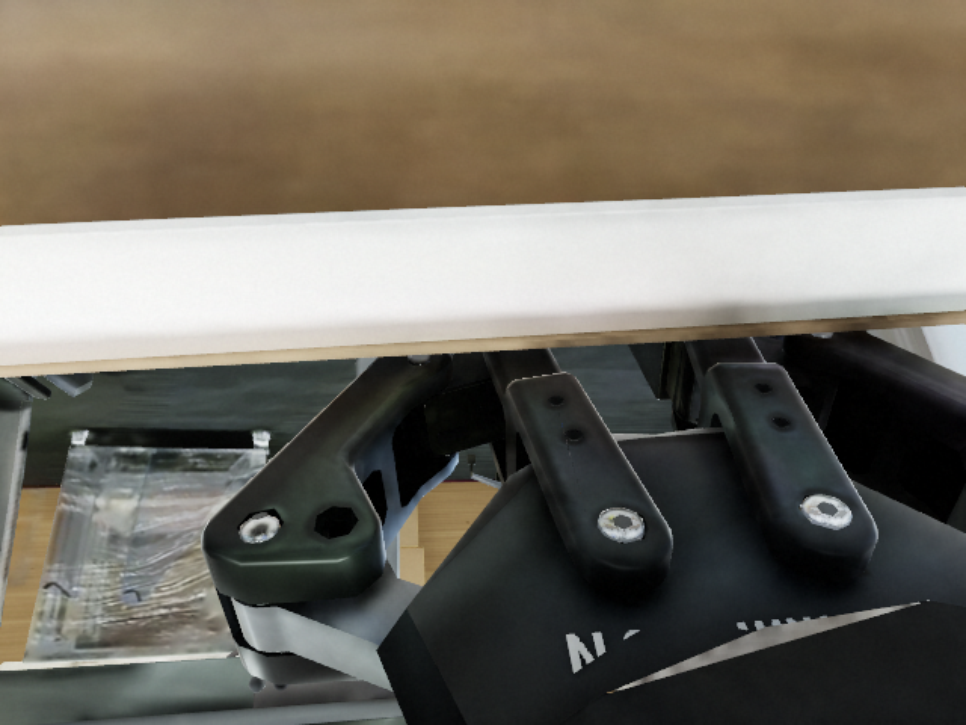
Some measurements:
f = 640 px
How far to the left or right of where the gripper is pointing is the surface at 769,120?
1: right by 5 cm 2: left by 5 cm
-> 1: right by 5 cm
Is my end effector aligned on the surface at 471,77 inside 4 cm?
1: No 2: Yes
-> 1: No
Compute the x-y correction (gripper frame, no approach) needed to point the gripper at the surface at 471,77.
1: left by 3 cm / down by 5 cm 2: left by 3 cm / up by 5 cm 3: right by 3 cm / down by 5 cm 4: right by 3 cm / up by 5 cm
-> 2: left by 3 cm / up by 5 cm
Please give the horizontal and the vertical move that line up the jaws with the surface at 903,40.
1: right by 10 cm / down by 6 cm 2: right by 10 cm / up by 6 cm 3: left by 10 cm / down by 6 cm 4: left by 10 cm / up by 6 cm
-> 2: right by 10 cm / up by 6 cm
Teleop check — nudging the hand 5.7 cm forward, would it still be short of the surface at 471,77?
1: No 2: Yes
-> 1: No
